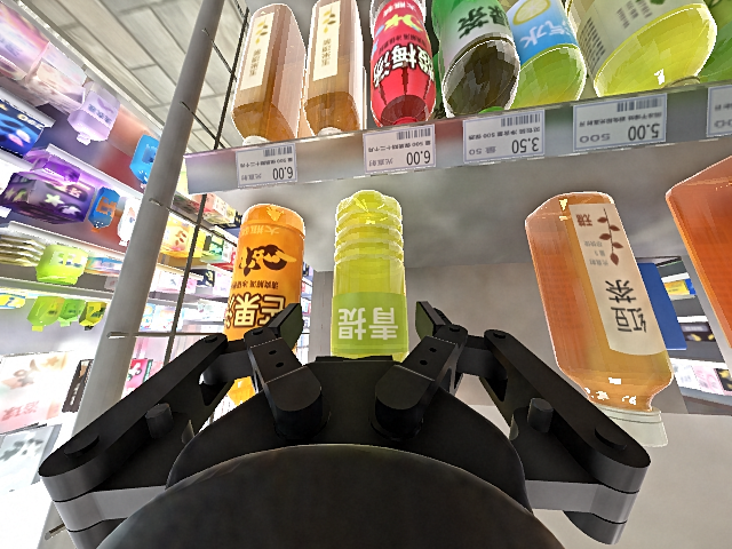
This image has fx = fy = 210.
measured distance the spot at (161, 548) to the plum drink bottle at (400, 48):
0.287 m
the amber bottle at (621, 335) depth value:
0.152 m
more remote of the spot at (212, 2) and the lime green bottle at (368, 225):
the spot at (212, 2)
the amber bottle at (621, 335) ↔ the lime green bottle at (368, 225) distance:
0.200 m
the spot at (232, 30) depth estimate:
0.824 m
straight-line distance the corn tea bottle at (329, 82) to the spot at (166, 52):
1.295 m
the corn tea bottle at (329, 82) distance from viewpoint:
0.199 m
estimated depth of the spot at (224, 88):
1.021 m
